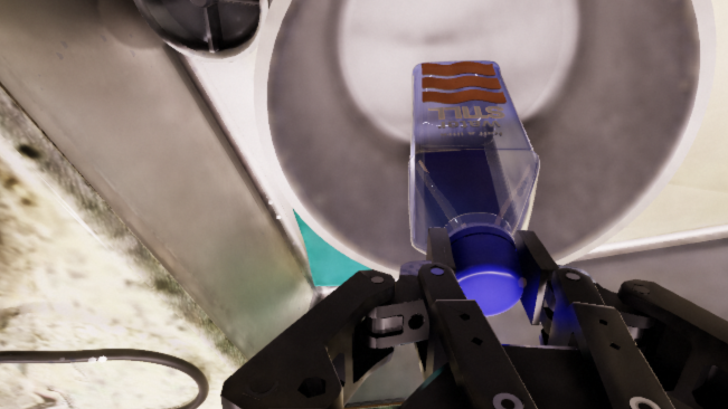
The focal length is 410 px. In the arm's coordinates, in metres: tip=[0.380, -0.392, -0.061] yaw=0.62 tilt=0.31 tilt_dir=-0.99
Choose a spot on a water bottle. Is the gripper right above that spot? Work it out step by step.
Water bottle: at (494, 165)
Where the gripper would land: (474, 239)
Error right in the image ~ 0.005 m
Error up in the image ~ 0.028 m
Image right, in the arm's axes = (cos(yaw), sin(yaw)) = (cos(0.62), sin(0.62)) = (0.814, 0.581)
Image up, in the arm's axes = (-sin(yaw), cos(yaw)) = (-0.581, 0.814)
Move = error right * image right + error up * image up = 0.005 * (0.814, 0.581) + 0.028 * (-0.581, 0.814) = (-0.012, 0.026) m
Target = tip + move = (0.380, -0.392) + (-0.012, 0.026) = (0.368, -0.366) m
Distance to move = sqrt((-0.012)**2 + 0.026**2) = 0.029 m
Lined up (within 0.02 m)? 0.029 >= 0.02, so no
